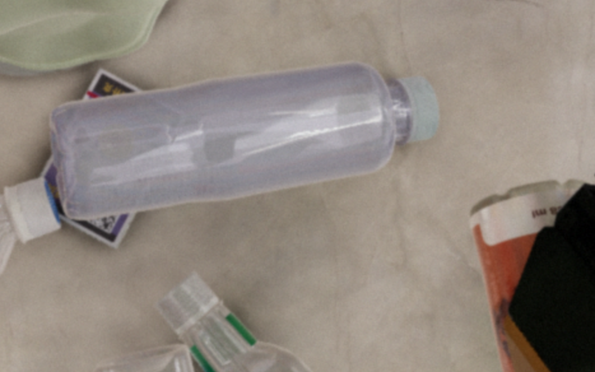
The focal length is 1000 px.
The 3D distance between pixel (x=124, y=251) and pixel (x=466, y=43) comes to 24.0 cm.
The 3D distance between pixel (x=14, y=333) and pixel (x=277, y=268) comes to 15.7 cm.
The 3D distance between pixel (x=519, y=222) and pixel (x=180, y=208) comes to 22.1 cm.
Comparing pixel (x=519, y=222) and pixel (x=124, y=251), the smaller distance from the camera belongs to pixel (x=519, y=222).
The range from the camera to pixel (x=180, y=208) is 58.4 cm.
Relative to the camera, pixel (x=466, y=43) sits at a depth of 61.4 cm.
